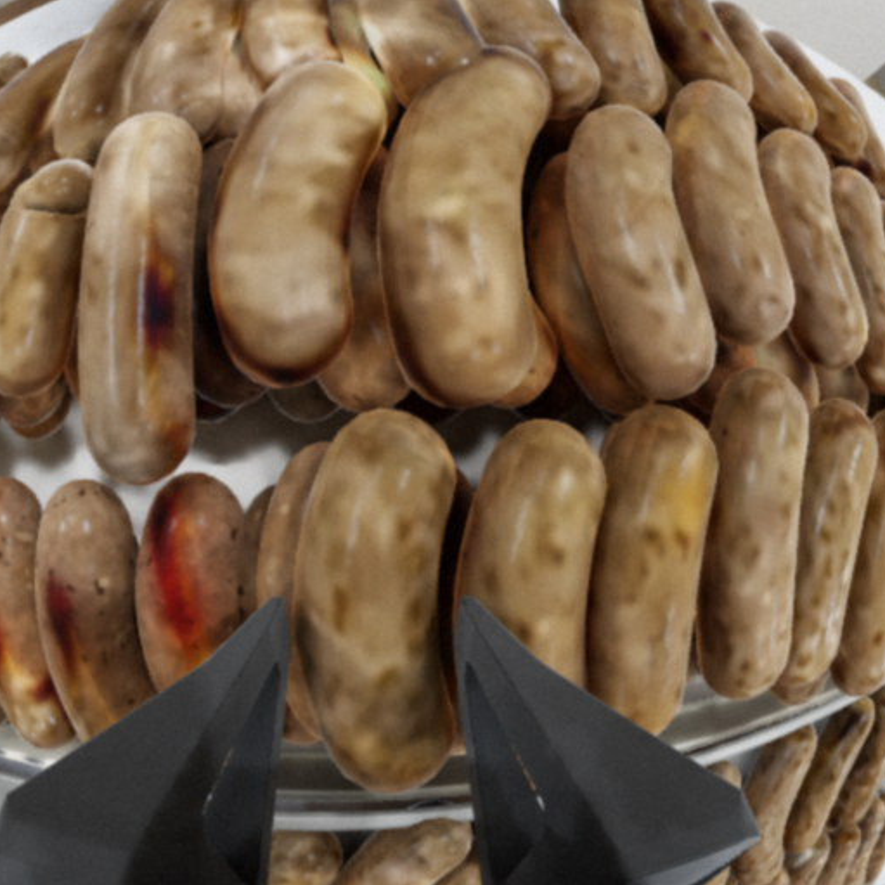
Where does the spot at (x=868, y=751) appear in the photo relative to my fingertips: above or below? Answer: In the photo, the spot at (x=868, y=751) is below the fingertips.
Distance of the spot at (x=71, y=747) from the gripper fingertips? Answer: Close to 169 mm.
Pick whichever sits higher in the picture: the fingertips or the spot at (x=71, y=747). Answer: In the picture, the fingertips appear higher than the spot at (x=71, y=747).
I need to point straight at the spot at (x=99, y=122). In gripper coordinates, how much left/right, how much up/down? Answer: Move the gripper 86 mm to the left and 129 mm up.
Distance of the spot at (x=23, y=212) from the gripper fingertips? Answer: Close to 141 mm.
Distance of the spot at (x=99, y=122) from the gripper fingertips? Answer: Close to 171 mm.
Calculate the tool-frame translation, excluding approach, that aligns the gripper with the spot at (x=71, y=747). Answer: In the end effector's frame, pointing the fingers straight at the spot at (x=71, y=747) calls for a shift of 135 mm to the left and 101 mm down.
